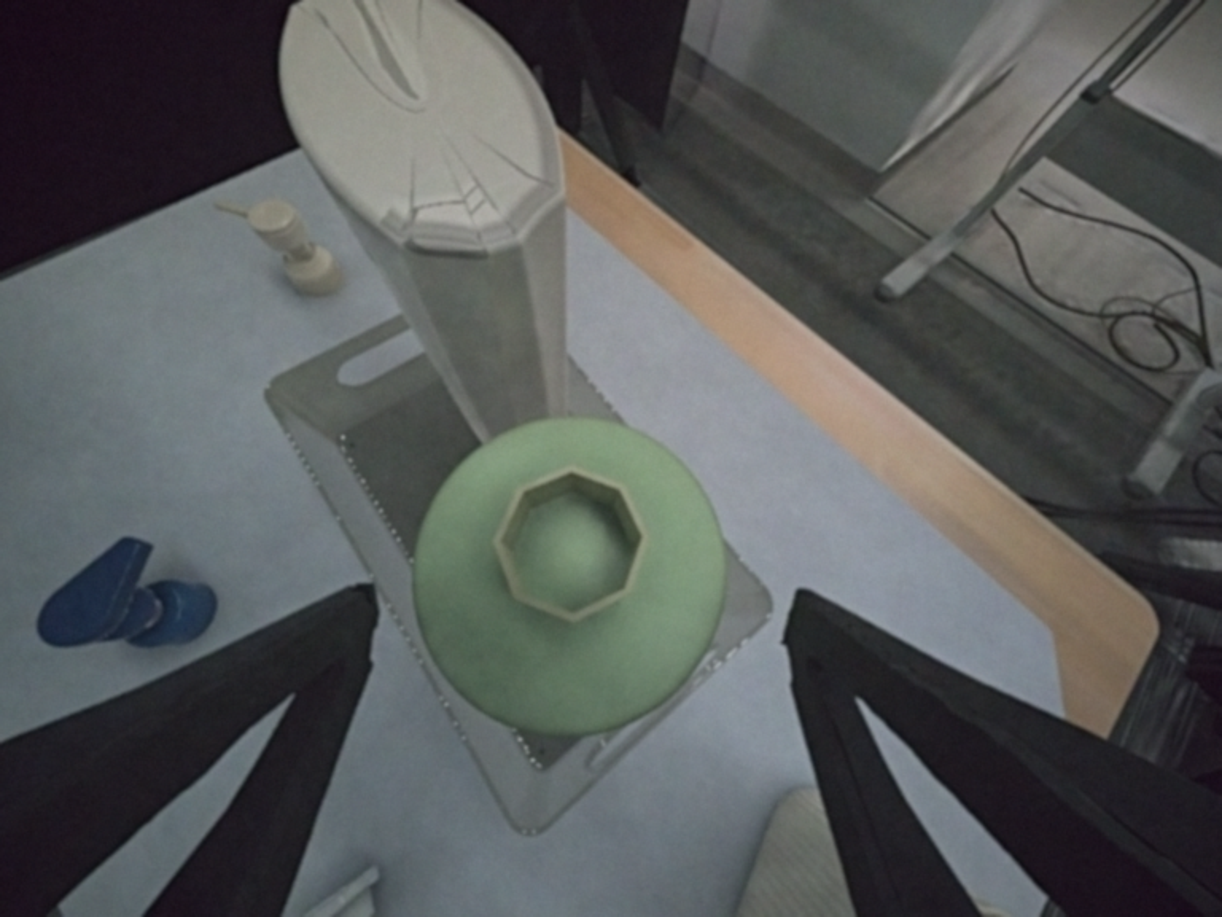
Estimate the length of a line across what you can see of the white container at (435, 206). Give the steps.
True span ≈ 5.3 cm
Endpoints: (364, 250), (556, 133)
Span in the image = √((556 − 364)² + (250 − 133)²) = 225 px
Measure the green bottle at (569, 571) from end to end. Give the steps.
True span ≈ 7.6 cm
Endpoints: (569, 415), (569, 737)
Span in the image = 737 − 415 = 322 px
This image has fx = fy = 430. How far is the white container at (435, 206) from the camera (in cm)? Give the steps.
Depth = focal length × true span / span in the image = 430 × 5.3 / 225 = 10.1 cm
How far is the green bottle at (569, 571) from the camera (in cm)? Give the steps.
Depth = focal length × true span / span in the image = 430 × 7.6 / 322 = 10.1 cm
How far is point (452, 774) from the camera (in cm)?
23.8
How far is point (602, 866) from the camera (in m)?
0.228
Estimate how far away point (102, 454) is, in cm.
28.6
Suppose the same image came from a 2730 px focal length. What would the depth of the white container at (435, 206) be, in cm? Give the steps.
Depth = focal length × true span / span in the image = 2730 × 5.3 / 225 = 64.3 cm
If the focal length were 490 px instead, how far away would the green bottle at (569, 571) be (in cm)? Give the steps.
Depth = focal length × true span / span in the image = 490 × 7.6 / 322 = 11.6 cm
